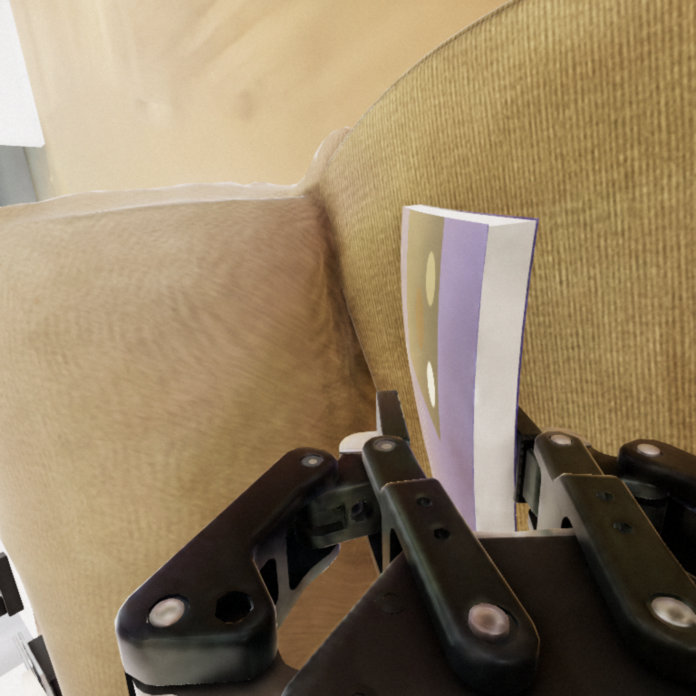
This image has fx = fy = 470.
Which would the camera see as farther away: the point at <692, 209> or the book at <480, 260>?
The point at <692, 209>

Which one is more in the foreground, the point at <49, 620> or the point at <418, 120>?
The point at <418, 120>

distance from camera to the point at <298, 388>?
38.5 centimeters

which is deeper the point at <115, 585> or the point at <554, 82>
The point at <115, 585>

Depth of the point at <642, 526> from the viewer?
8.0 centimeters

How far apart are the book at <480, 260> and the point at <49, 620> in real space, point to point?
41.6 centimeters

